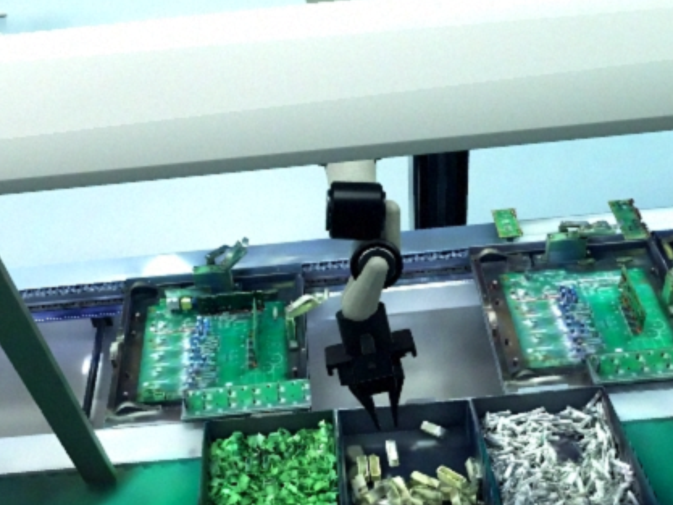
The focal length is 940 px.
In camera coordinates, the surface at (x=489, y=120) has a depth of 0.70 meters.
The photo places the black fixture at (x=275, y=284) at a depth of 1.43 meters.
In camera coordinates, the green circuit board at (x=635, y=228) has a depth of 1.45 meters.
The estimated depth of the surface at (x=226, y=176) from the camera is 2.85 meters.
